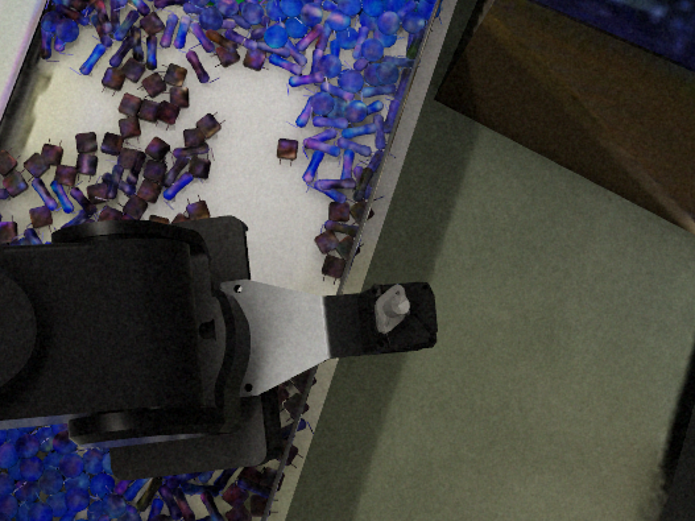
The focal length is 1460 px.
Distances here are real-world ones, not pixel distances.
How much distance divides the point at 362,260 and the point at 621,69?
0.504 feet

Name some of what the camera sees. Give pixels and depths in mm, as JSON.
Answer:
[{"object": "short brown carton", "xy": [530, 86], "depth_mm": 766}]

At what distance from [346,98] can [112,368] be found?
0.905ft

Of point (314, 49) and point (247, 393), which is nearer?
point (247, 393)

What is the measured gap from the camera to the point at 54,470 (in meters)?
0.672

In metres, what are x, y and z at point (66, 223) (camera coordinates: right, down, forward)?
(-0.134, -0.018, 0.693)

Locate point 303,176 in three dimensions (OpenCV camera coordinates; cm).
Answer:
(-2.1, -4.1, 70.9)

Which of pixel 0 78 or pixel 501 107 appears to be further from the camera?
pixel 501 107

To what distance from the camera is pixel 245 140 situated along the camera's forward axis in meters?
0.714

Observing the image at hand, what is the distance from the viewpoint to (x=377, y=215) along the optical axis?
715mm

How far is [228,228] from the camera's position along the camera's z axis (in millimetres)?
593

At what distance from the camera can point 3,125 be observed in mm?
702

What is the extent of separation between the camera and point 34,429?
681 mm

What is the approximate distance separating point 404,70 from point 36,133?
183 millimetres

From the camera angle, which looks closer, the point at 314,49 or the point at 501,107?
the point at 314,49

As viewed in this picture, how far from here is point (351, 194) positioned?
71.5 cm

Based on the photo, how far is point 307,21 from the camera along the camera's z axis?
0.721 m

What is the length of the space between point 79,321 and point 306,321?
0.125 metres
